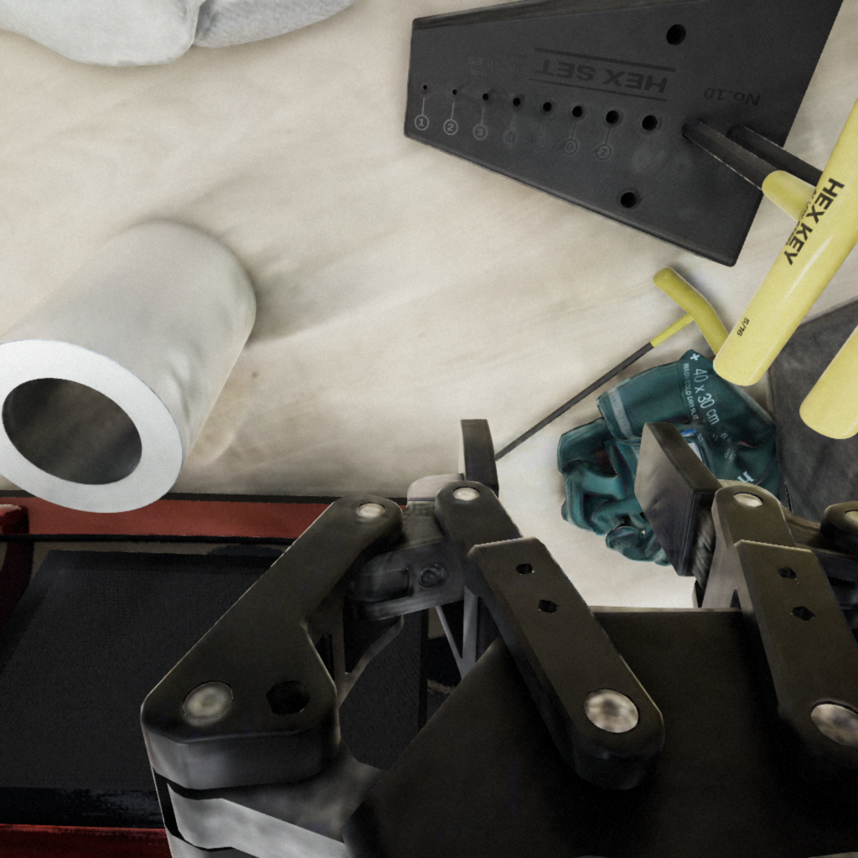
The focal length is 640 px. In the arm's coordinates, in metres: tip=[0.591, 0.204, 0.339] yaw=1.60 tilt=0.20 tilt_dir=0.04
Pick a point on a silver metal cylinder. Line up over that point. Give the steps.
Silver metal cylinder: pixel (173, 324)
Spot straight below the gripper: (493, 178)
Offset right in the image ≈ -0.164 m
Offset up in the image ≈ -0.043 m
Image right, in the arm's axes = (cos(yaw), sin(yaw)) = (cos(1.60), sin(1.60)) = (-0.029, 1.000)
Image up, in the arm's axes = (-sin(yaw), cos(yaw)) = (-1.000, -0.029)
Move = offset right * image right + offset up * image up = -0.164 * (-0.029, 1.000) + (-0.043) * (-1.000, -0.029) = (0.048, -0.163) m
New position = tip + move = (0.591, 0.204) + (0.048, -0.163) = (0.639, 0.041) m
Length of the move = sqrt(0.048^2 + (-0.163)^2) = 0.170 m
Lined up before moving (within 0.02 m)? 0.170 >= 0.02, so no
